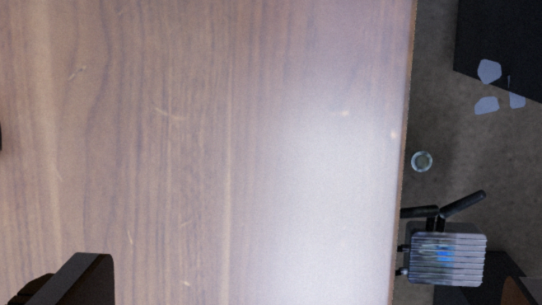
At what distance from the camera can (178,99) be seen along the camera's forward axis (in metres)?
0.415

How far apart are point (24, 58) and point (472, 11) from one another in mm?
886

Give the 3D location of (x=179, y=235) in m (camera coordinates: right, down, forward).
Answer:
(-0.058, 0.053, 0.432)

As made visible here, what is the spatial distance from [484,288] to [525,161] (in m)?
0.299

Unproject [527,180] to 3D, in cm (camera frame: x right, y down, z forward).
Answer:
(51.1, 5.4, 129.8)

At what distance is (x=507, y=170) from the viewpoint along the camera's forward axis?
1296 mm

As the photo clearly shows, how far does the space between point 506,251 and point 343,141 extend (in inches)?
40.67

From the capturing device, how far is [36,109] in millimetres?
420

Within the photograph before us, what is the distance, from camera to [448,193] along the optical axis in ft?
4.299

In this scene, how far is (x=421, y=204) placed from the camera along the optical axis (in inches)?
51.86

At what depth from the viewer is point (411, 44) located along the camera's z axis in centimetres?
40.3

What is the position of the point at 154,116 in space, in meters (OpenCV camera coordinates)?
(-0.070, -0.021, 0.418)

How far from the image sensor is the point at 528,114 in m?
1.273

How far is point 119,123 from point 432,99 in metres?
0.949

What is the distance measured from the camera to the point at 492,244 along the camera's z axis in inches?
52.27

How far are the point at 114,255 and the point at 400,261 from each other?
0.990 meters

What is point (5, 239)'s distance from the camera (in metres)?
0.438

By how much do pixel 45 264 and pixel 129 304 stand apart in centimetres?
5.9
